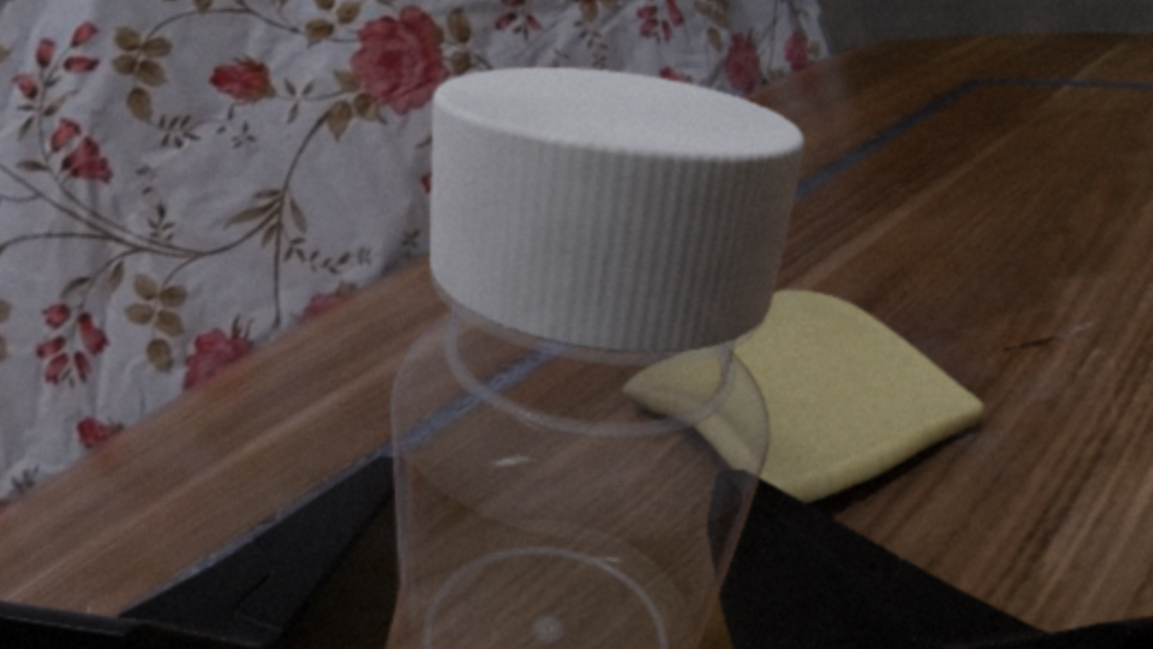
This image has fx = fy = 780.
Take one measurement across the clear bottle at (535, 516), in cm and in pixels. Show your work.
Physical size ≈ 4.0 cm
Edges: (395, 493), (735, 550)
Apparent size = sqrt((735 - 395)^2 + (550 - 493)^2) = 345 px
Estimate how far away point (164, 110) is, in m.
0.50
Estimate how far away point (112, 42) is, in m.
0.47
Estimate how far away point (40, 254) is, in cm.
48.0
